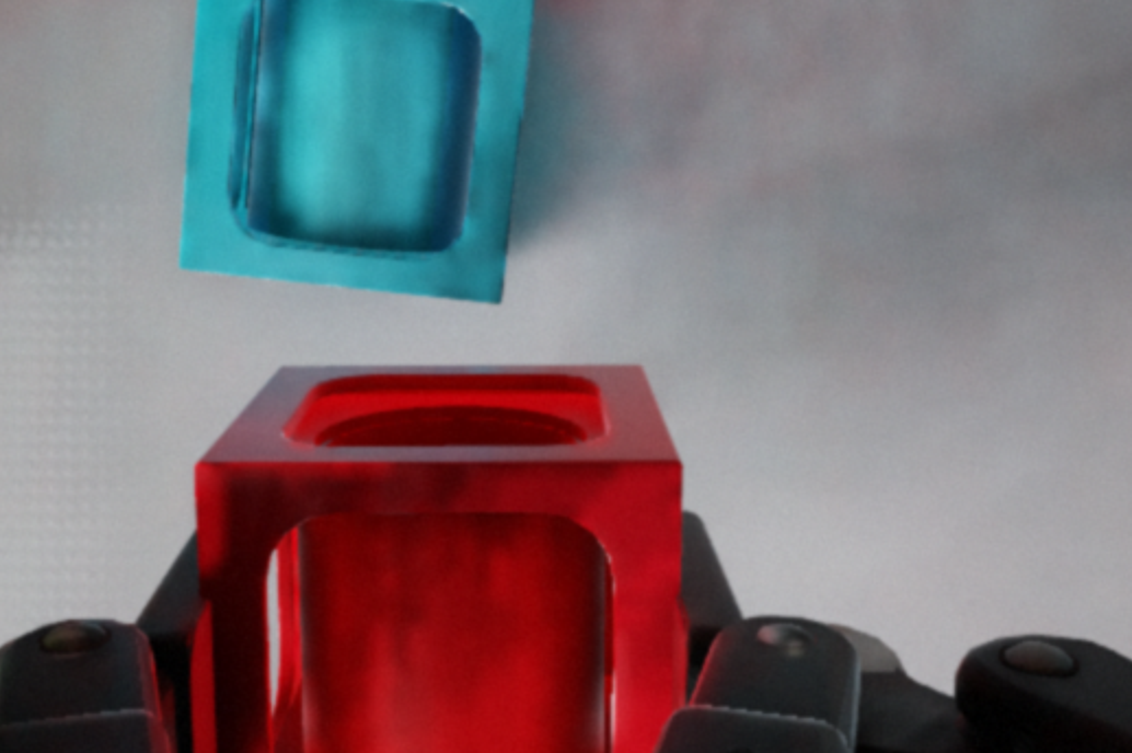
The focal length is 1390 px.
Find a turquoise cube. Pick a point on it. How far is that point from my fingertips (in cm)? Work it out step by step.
Where the fingertips would meet: at (454, 588), depth ≈ 16.0 cm
Turquoise cube: at (388, 174), depth ≈ 19.4 cm
Ahead = object depth − fingertip depth = 19.4 − 16.0 = 3.4 cm
Right of the fingertips ≈ -1.0 cm
Down from the fingertips ≈ -5.1 cm
Distance = √(ahead² + right² + down²) = √(3.4² + (-1.0)² + (-5.1)²) = 6.2 cm
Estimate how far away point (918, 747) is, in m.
0.10
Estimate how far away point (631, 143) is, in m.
0.23
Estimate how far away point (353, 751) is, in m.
0.14
